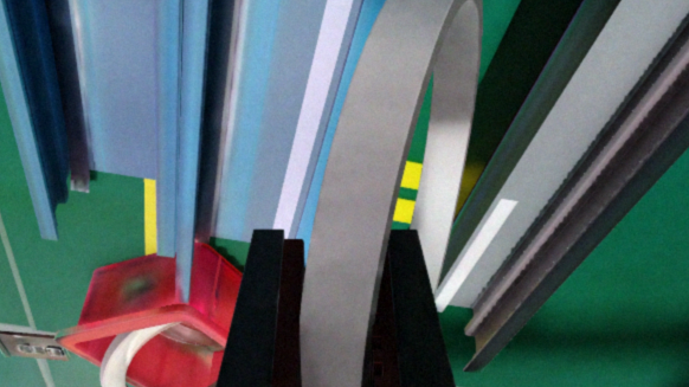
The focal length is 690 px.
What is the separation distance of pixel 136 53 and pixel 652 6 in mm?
199

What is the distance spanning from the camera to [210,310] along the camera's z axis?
0.38 metres

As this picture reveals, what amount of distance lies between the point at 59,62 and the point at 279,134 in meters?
0.10

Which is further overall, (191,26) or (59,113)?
(59,113)

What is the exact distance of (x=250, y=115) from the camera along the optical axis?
30.7 cm

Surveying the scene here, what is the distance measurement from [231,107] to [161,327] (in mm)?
168

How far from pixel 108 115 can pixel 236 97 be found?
6.2 centimetres

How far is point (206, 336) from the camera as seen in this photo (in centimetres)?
47.8

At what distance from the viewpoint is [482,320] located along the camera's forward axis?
410 mm

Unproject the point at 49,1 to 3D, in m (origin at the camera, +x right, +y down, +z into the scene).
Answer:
(-0.112, -0.073, 0.260)

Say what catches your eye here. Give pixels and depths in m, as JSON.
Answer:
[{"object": "small square plate", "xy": [5, 342], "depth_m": 0.512}, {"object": "white tape roll", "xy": [384, 84], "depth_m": 0.088}]

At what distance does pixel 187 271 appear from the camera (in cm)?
33.4

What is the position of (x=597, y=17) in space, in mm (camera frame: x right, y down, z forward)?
(75, -52, 204)

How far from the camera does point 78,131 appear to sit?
320mm

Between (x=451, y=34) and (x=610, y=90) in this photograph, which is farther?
(x=610, y=90)

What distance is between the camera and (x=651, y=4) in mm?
251

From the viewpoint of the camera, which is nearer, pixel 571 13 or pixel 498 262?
pixel 571 13

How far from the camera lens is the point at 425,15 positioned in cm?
9.4
